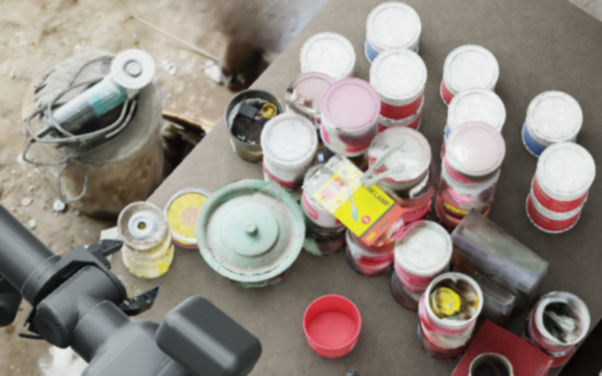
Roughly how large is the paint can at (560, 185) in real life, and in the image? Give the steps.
Physical span ≈ 14.8 cm
Edge pixels: (551, 213), (574, 143)
Span in the image = √((574 − 551)² + (213 − 143)²) = 74 px
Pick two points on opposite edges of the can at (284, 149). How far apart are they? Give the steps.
Physical span ≈ 10.1 cm
Edge pixels: (263, 151), (316, 148)
Span in the image = √((316 − 263)² + (151 − 148)²) = 53 px
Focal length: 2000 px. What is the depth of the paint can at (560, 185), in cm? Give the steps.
Depth = focal length × physical span ÷ span in the image = 2000 × 14.8 ÷ 74 = 400.0 cm
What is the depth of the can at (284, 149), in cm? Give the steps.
Depth = focal length × physical span ÷ span in the image = 2000 × 10.1 ÷ 53 = 381.1 cm
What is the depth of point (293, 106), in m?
3.863
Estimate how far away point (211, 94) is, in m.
4.833
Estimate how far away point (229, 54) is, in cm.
487.2
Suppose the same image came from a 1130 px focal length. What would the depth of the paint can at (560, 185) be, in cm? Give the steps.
Depth = focal length × physical span ÷ span in the image = 1130 × 14.8 ÷ 74 = 226.0 cm
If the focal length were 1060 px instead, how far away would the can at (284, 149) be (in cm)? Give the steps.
Depth = focal length × physical span ÷ span in the image = 1060 × 10.1 ÷ 53 = 202.0 cm
